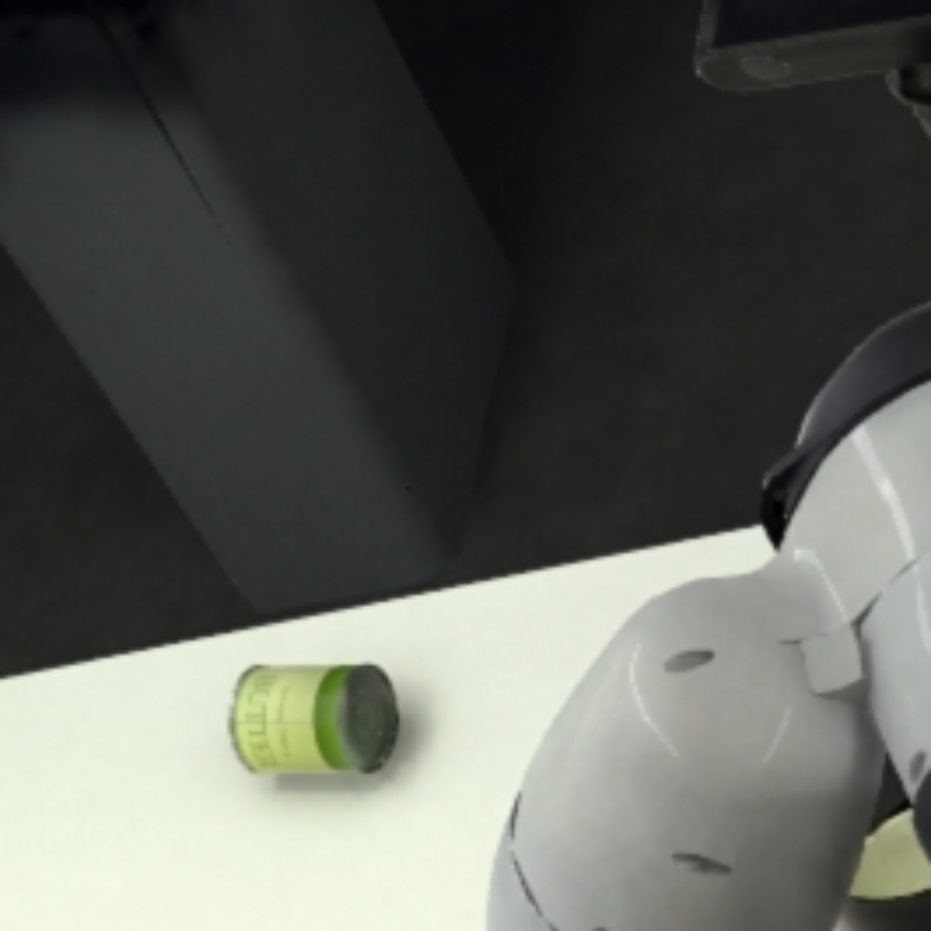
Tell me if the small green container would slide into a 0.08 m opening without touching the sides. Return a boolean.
True
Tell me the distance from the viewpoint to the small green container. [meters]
3.72 m or so.
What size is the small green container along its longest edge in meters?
Somewhere around 0.07 m.
